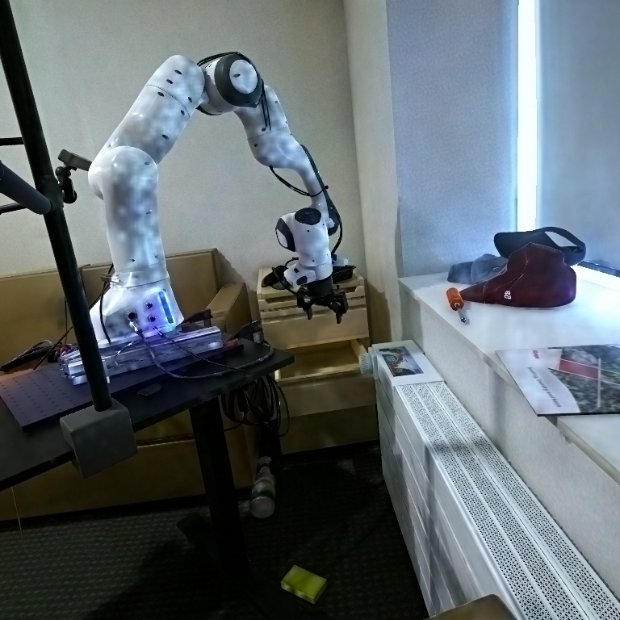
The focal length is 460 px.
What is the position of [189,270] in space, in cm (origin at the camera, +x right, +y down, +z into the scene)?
(-53.1, -17.2, 201.7)

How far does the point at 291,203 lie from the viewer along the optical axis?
211.2 centimetres

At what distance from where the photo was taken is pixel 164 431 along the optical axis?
1586 mm

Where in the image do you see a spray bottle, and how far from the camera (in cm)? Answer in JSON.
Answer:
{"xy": [266, 479], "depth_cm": 167.4}

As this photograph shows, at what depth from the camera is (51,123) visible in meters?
1.983

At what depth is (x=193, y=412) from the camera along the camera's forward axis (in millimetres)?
1180

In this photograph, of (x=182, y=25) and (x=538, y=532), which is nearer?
(x=538, y=532)

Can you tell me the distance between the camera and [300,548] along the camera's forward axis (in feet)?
4.723

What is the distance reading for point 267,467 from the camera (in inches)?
70.12

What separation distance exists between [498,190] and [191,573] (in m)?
1.479

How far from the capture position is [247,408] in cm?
110.9

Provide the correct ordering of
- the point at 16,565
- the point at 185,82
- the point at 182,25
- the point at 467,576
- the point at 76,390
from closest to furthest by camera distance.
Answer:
the point at 467,576 < the point at 76,390 < the point at 185,82 < the point at 16,565 < the point at 182,25

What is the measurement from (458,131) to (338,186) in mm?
842

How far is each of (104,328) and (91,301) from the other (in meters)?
1.238

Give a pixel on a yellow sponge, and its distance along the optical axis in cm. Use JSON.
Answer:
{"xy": [304, 581], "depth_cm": 129.1}

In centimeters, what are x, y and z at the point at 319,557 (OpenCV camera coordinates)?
(2.8, 75.4, 139.7)

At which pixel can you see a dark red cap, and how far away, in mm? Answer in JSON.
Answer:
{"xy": [542, 273], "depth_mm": 982}

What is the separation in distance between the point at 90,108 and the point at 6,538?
5.654 feet

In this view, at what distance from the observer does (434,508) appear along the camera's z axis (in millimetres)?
823

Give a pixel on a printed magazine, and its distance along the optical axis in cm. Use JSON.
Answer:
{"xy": [552, 392], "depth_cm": 62.0}

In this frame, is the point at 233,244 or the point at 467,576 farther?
the point at 233,244
